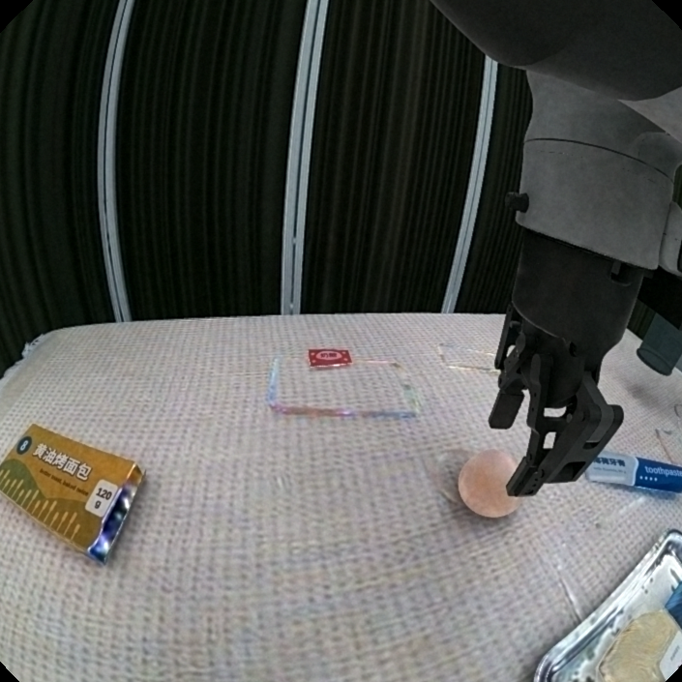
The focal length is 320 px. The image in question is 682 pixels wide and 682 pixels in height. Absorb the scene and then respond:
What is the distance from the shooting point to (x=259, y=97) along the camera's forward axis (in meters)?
0.622

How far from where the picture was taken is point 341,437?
30.3cm

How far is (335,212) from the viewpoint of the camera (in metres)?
0.848

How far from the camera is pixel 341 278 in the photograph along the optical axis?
0.956 m

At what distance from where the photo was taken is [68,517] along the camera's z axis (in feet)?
0.503

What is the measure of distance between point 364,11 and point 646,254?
38.18 inches

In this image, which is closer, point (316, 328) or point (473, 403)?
point (473, 403)

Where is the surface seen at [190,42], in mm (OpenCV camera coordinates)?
(-361, -718, 466)

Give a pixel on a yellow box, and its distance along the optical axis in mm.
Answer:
(53, 468), 183 mm

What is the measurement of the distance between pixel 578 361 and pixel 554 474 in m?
0.062

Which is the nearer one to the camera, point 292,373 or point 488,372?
point 292,373

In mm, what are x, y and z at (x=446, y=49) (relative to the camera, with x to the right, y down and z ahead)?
(302, -845, 620)

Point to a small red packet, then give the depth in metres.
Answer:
[315, 359], 0.405 metres

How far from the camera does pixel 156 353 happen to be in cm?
39.2

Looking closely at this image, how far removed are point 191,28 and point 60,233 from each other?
1.883 feet

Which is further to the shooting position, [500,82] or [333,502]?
[500,82]

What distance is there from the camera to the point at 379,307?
1.028m

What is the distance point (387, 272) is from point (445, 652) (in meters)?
0.941

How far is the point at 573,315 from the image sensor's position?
126 millimetres
